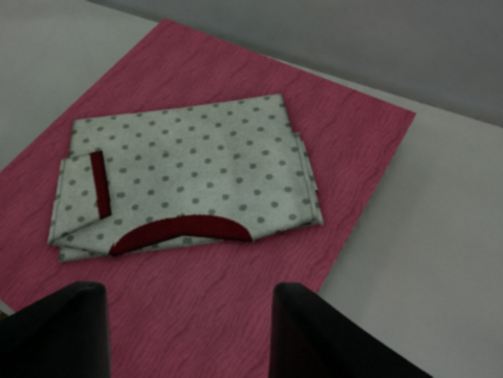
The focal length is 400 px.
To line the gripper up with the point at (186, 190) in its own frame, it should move 30mm left and 70mm down.
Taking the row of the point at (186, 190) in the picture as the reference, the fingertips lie below it.
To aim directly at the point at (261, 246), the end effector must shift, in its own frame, down.
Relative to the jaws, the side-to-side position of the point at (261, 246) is 57mm right.
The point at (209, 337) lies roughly 348mm from the fingertips.
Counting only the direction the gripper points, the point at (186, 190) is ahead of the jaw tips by 402mm.
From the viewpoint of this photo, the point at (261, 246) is 449mm away.
